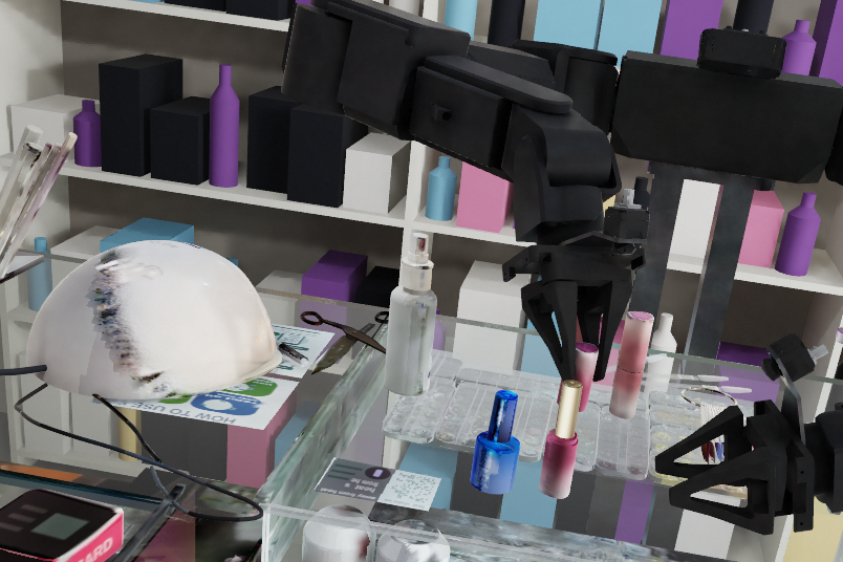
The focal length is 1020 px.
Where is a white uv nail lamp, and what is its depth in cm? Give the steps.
Pixel: (122, 302)
Edges: (34, 319), (270, 319)
Apparent size = 270 - 34 = 236 px
Real size ≈ 20.4 cm
Depth = focal length × real size / apparent size = 1020 × 20.4 / 236 = 88.2 cm
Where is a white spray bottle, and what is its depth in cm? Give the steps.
Pixel: (404, 316)
Edges: (386, 339), (432, 343)
Apparent size = √((432 - 386)² + (343 - 339)²) = 46 px
Real size ≈ 4.2 cm
Depth = focal length × real size / apparent size = 1020 × 4.2 / 46 = 93.1 cm
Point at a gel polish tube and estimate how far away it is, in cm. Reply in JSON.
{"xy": [626, 389], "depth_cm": 94.1}
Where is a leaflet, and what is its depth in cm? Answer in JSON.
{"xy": [246, 406], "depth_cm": 88.7}
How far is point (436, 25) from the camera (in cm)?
93.9
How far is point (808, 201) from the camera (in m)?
2.23
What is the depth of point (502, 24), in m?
2.16
